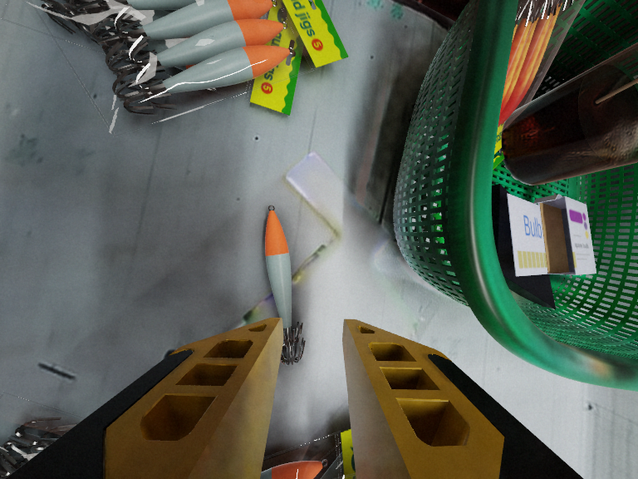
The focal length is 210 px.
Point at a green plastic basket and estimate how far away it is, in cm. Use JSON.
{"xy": [473, 165], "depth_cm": 8.4}
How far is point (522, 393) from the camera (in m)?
0.216
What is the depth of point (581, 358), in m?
0.097
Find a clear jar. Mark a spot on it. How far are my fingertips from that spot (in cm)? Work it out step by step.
Where the fingertips would meet: pixel (312, 329), depth ≈ 9.2 cm
Clear jar: pixel (575, 137), depth ≈ 16.7 cm
Forward = object depth − fingertip depth = 16.7 − 9.2 = 7.5 cm
Right of the fingertips ≈ 20.4 cm
Down from the fingertips ≈ -11.9 cm
Straight-line distance = √(forward² + right² + down²) = √(7.5² + 20.4² + (-11.9)²) = 24.8 cm
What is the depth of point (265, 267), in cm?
15.6
